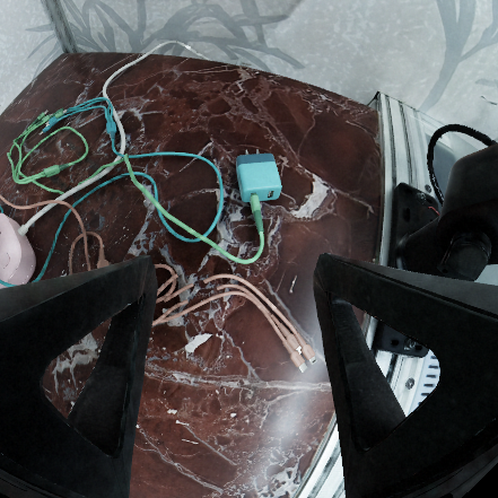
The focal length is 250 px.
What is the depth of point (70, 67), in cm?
40.7
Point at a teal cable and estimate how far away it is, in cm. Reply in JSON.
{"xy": [112, 127], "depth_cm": 30.3}
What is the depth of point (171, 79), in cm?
36.2
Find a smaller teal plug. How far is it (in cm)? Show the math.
Pixel: (253, 184)
Opposite edges: (240, 195), (281, 184)
Size in the image = sqrt((281 - 240)**2 + (195 - 184)**2) = 42 px
Real size ~ 4.2 cm
Distance = focal length * real size / size in the image = 250 * 4.2 / 42 = 25.0 cm
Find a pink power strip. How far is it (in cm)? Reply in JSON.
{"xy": [11, 270], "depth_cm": 20.1}
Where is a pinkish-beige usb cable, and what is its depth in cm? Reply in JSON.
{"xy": [294, 342], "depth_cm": 20.3}
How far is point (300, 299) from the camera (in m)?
0.225
